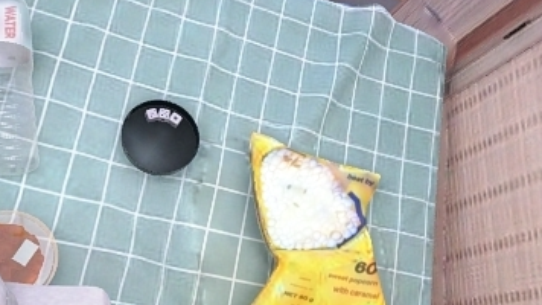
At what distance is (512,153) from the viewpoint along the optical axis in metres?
0.783

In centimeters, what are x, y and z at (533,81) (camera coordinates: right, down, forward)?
(30.6, -8.2, 75.9)

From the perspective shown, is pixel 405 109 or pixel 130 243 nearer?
pixel 130 243

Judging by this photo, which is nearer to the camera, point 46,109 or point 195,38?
point 46,109

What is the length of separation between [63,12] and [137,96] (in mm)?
121

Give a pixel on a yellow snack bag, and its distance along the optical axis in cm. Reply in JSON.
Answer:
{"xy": [331, 200], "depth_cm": 72.2}

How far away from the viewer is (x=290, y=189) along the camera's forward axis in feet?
2.305

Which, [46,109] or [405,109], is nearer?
[46,109]

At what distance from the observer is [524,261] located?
745mm

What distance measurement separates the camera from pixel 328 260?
691 millimetres

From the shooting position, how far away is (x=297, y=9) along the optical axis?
0.834 metres

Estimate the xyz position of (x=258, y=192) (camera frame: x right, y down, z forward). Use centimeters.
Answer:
(-1.3, 4.3, 69.1)

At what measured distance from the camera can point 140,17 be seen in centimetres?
76.3

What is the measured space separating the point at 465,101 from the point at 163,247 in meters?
0.456

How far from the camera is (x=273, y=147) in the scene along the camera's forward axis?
731 millimetres

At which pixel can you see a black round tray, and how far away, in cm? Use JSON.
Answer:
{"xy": [157, 151], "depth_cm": 71.5}

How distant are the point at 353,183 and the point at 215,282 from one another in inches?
7.70

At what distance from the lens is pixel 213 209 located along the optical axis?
71.9cm

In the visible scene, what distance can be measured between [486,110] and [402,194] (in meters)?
0.160
